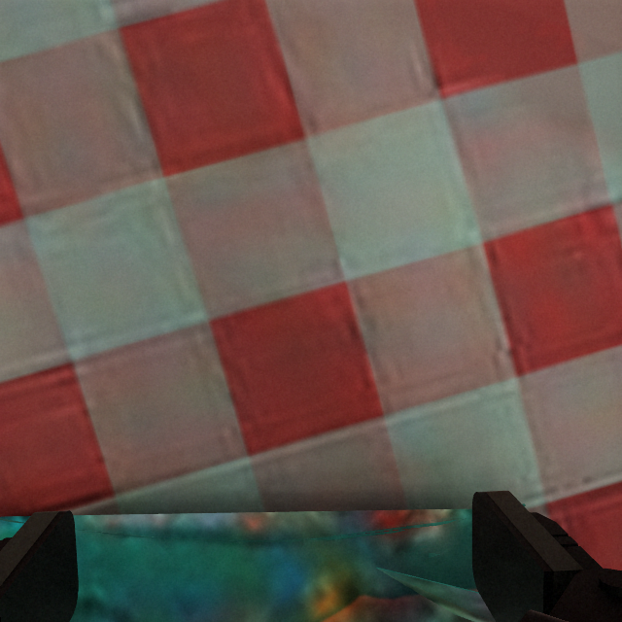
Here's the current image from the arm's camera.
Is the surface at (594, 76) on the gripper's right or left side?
Looks like right.
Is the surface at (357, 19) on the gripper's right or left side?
Looks like right.
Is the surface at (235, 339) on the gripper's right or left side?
Looks like left.
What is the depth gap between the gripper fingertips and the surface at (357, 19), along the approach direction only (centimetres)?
Around 4.3 cm forward.
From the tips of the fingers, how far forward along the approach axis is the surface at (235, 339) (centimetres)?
Something like 4.2 cm.
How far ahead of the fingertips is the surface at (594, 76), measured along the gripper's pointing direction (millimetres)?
Around 43 mm forward.
